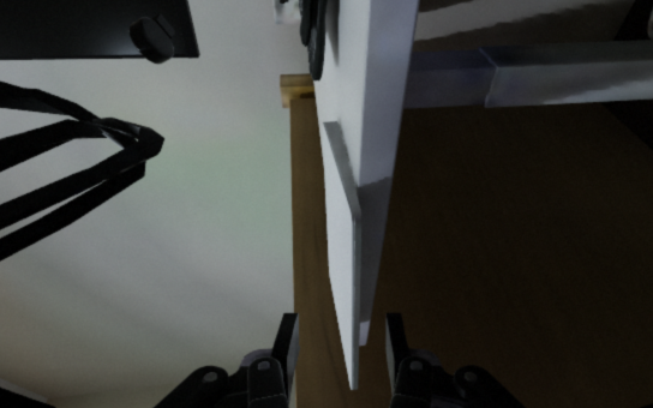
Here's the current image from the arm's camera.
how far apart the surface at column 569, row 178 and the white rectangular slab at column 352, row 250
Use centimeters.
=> 63.5 cm
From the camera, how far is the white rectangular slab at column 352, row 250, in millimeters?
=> 181 mm
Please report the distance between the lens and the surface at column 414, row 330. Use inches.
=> 18.2 in
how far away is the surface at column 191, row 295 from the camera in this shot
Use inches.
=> 67.2 in
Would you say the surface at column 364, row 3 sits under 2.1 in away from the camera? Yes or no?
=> no
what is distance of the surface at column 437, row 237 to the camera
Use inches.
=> 22.0 in
